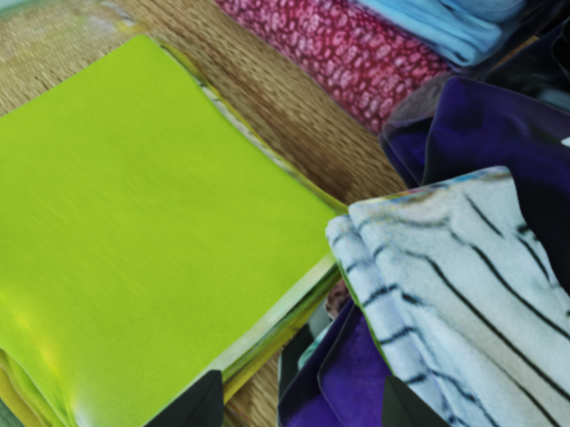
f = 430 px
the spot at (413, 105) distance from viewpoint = 36 cm
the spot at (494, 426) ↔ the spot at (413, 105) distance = 26 cm
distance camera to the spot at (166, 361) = 27 cm
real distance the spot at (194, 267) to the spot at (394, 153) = 18 cm
